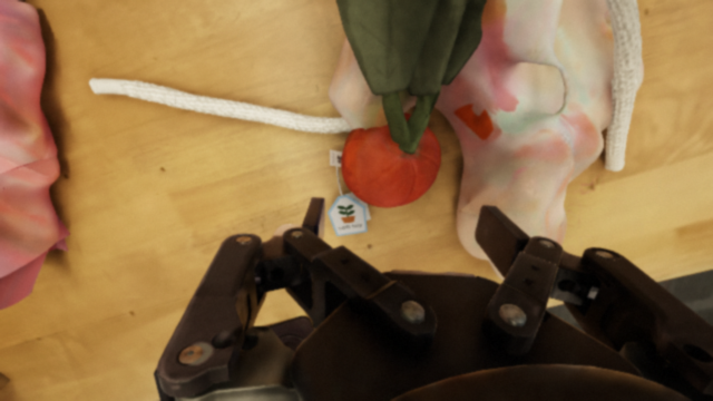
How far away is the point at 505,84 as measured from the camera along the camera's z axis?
0.700ft

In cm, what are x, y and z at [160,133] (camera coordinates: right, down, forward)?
(-17.4, -6.0, 26.0)

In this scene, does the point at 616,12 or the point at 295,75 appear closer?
the point at 616,12

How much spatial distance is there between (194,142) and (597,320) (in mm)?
297

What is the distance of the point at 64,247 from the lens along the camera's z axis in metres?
0.30

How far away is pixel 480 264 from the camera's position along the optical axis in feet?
1.05

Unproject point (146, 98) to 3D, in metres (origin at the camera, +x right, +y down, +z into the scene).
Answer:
(-0.170, -0.082, 0.236)

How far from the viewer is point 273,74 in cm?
24.1

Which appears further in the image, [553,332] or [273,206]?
[273,206]

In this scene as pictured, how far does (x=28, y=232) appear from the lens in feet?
0.84

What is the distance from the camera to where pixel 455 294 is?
3.52 inches

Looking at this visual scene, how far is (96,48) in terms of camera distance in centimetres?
23.2

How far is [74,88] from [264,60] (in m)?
0.16

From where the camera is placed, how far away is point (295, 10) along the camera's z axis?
223 millimetres

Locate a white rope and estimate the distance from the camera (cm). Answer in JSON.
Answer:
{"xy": [627, 59], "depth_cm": 18.6}

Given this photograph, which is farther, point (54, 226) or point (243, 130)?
point (54, 226)

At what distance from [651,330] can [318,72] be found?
242mm

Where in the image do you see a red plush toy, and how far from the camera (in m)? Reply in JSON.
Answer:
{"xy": [410, 150], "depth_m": 0.209}

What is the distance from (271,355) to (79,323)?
0.43 meters
